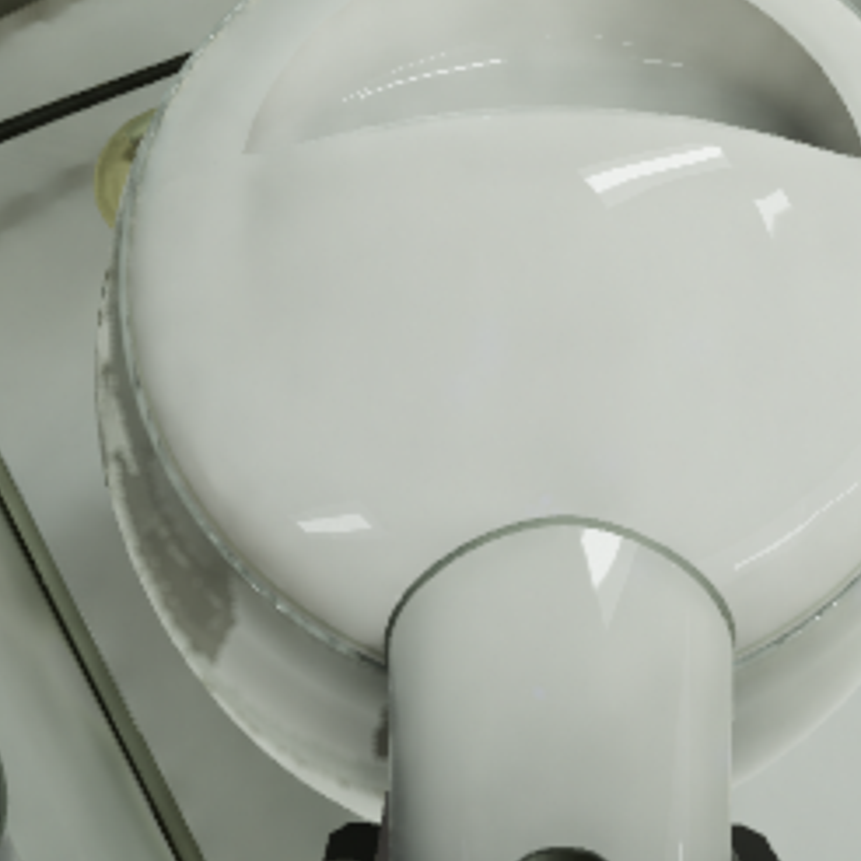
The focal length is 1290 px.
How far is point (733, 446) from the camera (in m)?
0.138
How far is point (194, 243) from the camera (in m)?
0.148
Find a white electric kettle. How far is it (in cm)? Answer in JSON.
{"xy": [481, 376], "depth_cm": 13.7}
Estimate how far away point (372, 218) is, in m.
0.140
